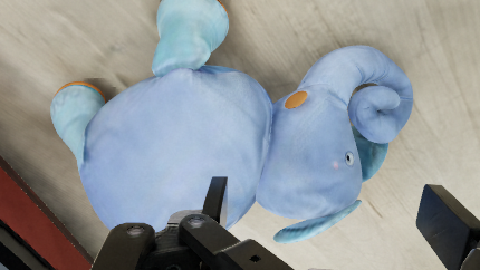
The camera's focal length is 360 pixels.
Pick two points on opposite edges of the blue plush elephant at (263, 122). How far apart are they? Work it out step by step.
Real size ≈ 25.8 cm
Endpoints: (51, 105), (398, 134)
Size in the image = √((398 - 51)² + (134 - 105)²) = 348 px
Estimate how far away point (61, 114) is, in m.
0.268
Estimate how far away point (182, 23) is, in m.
0.215
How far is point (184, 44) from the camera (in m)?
0.208
